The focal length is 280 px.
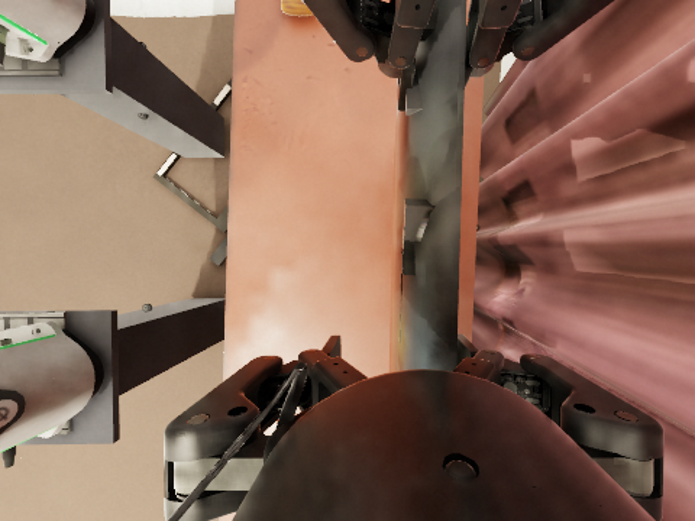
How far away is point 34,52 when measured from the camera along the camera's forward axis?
51.8 cm

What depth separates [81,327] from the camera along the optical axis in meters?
0.552

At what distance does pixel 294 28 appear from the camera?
19.54 inches

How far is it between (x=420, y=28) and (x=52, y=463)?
162.7 centimetres

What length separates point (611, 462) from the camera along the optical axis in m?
0.066

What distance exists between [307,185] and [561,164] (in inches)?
15.12

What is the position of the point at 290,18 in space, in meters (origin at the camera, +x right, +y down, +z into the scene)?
(-0.088, -0.417, 0.497)

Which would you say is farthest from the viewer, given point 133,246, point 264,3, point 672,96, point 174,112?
point 133,246

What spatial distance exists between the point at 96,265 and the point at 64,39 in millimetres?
775

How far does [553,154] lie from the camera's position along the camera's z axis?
322mm

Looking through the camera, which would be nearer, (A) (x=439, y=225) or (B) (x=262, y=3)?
(A) (x=439, y=225)

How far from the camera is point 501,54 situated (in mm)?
124

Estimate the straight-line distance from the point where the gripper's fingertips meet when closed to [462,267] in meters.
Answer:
0.332

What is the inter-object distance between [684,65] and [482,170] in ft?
1.872

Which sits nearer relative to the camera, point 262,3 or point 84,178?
point 262,3

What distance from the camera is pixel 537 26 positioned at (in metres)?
0.105

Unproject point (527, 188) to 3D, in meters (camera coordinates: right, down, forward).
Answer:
(0.310, -0.121, 0.428)

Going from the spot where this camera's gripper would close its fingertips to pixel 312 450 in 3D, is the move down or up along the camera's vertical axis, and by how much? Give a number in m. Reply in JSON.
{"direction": "up", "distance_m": 0.030}

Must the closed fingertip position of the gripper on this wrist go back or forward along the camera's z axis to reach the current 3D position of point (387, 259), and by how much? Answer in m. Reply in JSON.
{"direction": "forward", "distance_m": 0.297}

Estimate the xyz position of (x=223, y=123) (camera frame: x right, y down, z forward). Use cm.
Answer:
(-39.1, -45.8, 100.1)

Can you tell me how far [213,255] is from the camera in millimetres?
1005

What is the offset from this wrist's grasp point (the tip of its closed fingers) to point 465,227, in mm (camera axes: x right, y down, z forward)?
(179, -115, 278)

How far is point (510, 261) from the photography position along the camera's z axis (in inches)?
20.10

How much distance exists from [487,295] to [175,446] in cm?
53.9

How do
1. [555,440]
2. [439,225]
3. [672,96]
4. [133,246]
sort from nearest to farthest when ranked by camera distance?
[555,440] < [439,225] < [672,96] < [133,246]

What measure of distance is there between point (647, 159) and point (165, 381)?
1322 mm

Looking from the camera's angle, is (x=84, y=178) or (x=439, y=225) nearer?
(x=439, y=225)
